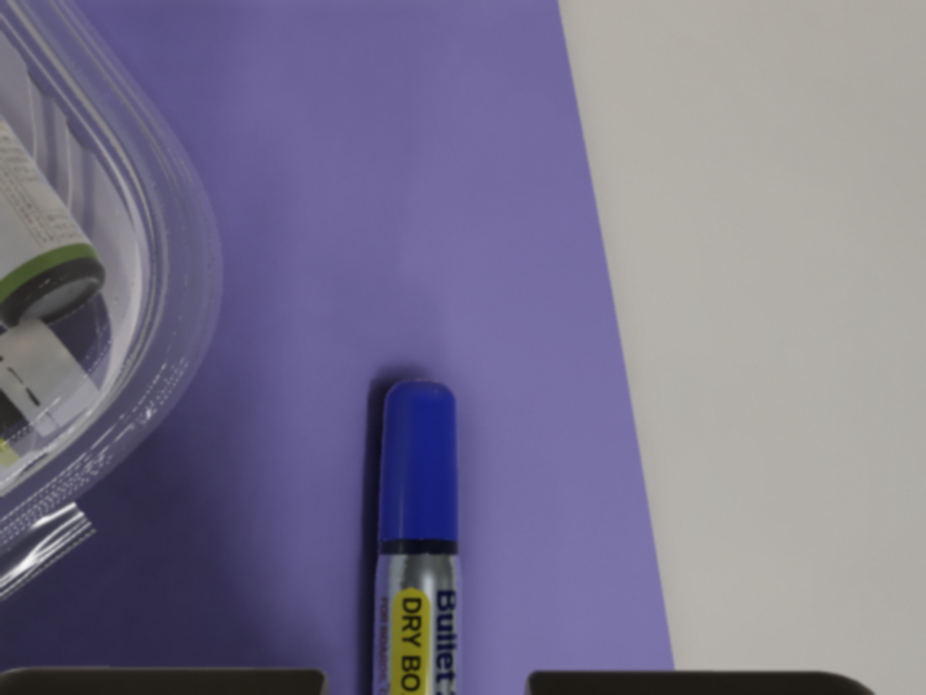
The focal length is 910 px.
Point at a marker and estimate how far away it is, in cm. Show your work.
Location: (411, 626)
Edges: (375, 616), (461, 616)
Span in the image = 461 - 375 = 86 px
Real span ≈ 1.9 cm
Depth = focal length · real span / span in the image = 910 · 1.9 / 86 = 20.1 cm
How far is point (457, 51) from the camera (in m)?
0.249
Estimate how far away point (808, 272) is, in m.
0.267
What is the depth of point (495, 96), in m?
0.249
